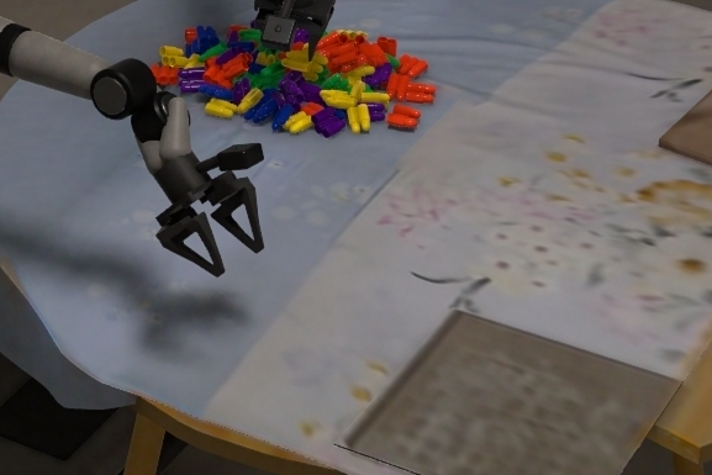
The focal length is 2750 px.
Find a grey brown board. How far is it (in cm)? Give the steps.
Pixel: (547, 417)
Endpoints: (392, 377), (634, 454)
Apparent size = √((634 − 392)² + (454 − 377)²) = 254 px
Actual size ≈ 30.8 cm
Depth = focal length × actual size ÷ apparent size = 2750 × 30.8 ÷ 254 = 333.5 cm
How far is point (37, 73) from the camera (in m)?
3.335
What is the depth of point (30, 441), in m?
3.960
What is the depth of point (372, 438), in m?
3.206
